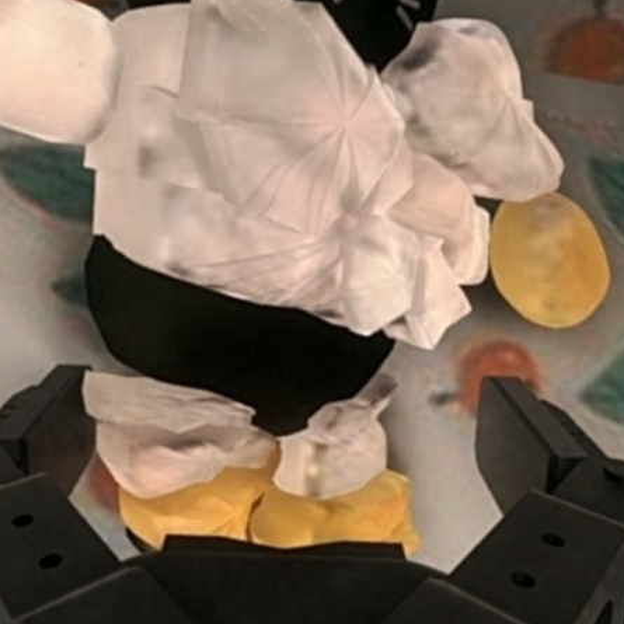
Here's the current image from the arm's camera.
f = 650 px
Give me the depth of pixel <250, 575>.
Answer: about 0.080 m
Less than 0.07 m between the lens and pixel <177, 401>? True or false?
Answer: false
Guess how far pixel <555, 429> is from the lens.
Answer: about 0.120 m
What distance separates pixel <182, 297> from the camera?
Answer: about 0.117 m
Tell me which of pixel <283, 293> and pixel <150, 512> sits nearer to the lens.
Answer: pixel <283, 293>
